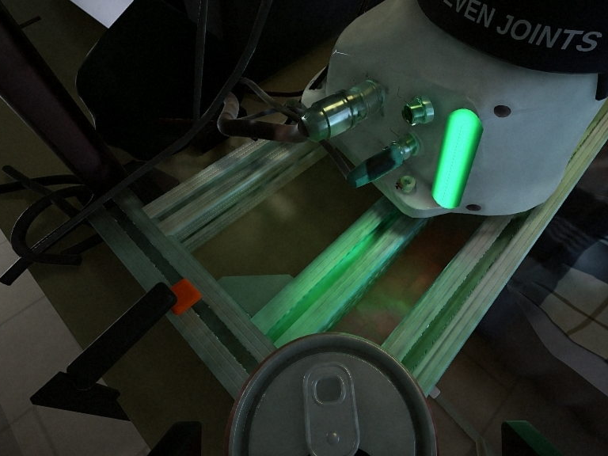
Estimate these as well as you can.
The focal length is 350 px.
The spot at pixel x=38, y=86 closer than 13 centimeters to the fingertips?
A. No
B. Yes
A.
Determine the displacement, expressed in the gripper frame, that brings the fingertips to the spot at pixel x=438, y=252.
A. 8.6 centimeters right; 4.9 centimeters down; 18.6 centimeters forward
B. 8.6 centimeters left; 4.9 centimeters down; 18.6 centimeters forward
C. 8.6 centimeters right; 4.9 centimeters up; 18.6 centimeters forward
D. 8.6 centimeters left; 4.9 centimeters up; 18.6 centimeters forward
C.
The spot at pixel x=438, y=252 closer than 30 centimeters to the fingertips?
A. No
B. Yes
B.
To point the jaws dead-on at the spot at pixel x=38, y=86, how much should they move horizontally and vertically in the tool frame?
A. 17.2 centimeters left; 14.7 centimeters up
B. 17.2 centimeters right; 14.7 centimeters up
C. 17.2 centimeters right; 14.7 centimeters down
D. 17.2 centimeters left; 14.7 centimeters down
A.
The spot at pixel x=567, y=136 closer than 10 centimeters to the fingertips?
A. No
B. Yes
A.
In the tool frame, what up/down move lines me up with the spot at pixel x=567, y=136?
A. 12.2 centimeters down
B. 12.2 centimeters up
B.
